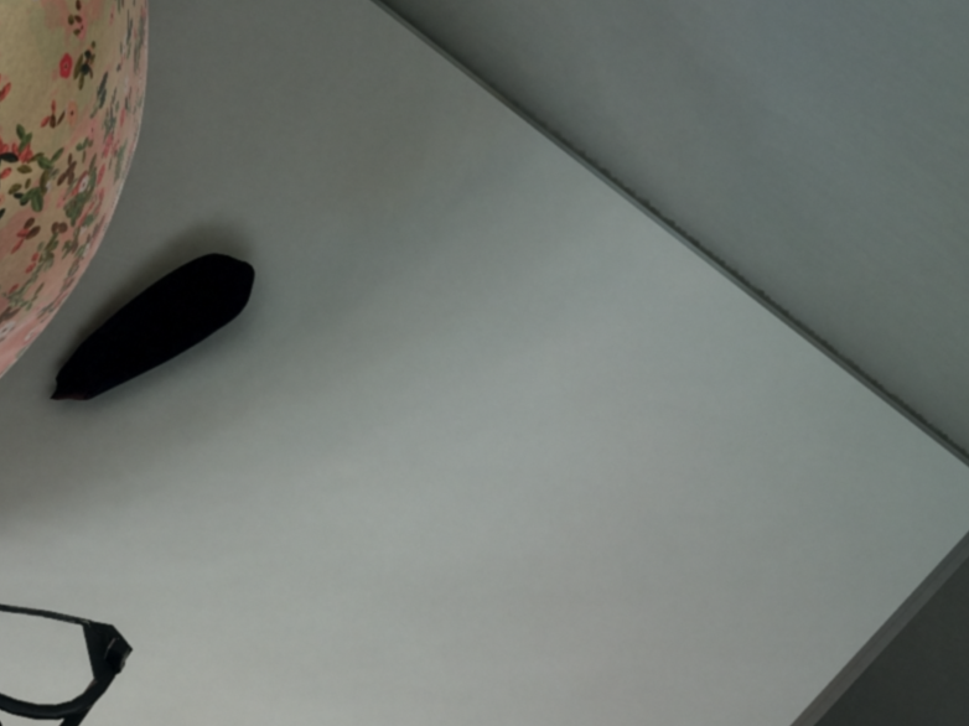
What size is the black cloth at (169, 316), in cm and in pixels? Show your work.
Physical size: about 11.6 cm
Edge pixels: (50, 396), (250, 263)
Size in the image = sqrt((250 - 50)^2 + (396 - 263)^2) = 240 px
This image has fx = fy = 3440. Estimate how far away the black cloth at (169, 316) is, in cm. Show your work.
Depth = focal length * physical size / size in the image = 3440 * 11.6 / 240 = 166.3 cm
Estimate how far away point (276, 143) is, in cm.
173.9
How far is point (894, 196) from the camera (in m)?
1.557
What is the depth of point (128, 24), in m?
1.520
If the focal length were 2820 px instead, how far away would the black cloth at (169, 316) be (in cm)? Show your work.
Depth = focal length * physical size / size in the image = 2820 * 11.6 / 240 = 136.3 cm
